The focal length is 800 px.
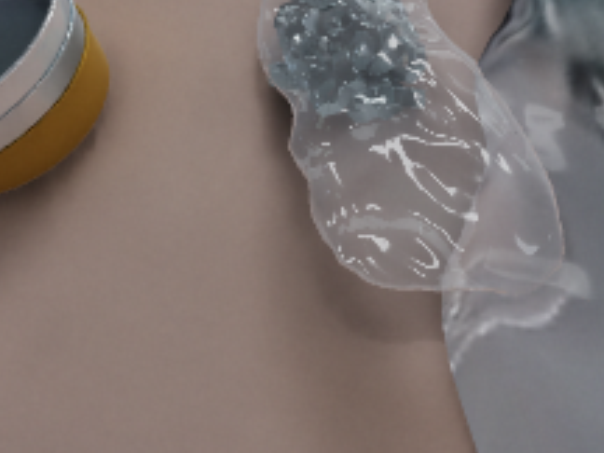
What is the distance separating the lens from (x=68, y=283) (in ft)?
0.816

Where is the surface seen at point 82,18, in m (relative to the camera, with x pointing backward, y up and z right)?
(-0.273, 0.073, -0.076)

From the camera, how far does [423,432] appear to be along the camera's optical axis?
20.8cm

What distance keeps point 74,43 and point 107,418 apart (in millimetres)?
118

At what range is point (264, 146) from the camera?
0.260 metres

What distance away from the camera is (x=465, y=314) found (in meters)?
0.215

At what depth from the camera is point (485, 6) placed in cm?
27.2

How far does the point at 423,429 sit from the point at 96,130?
0.150 meters

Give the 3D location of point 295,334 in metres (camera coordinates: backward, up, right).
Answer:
(-0.227, -0.029, -0.002)

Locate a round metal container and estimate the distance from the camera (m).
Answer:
(6, 26), 0.266 m

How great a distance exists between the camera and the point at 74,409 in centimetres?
22.8

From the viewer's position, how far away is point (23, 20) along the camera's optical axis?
265 millimetres

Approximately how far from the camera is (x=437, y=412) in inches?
8.24
